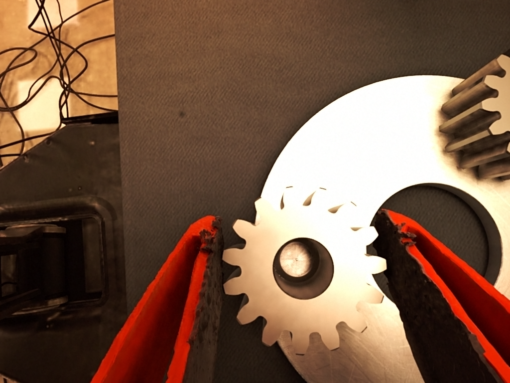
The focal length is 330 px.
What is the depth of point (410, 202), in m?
0.136
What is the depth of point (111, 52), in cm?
110.1
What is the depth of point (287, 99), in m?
0.142
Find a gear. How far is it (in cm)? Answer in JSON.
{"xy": [331, 239], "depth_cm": 8.5}
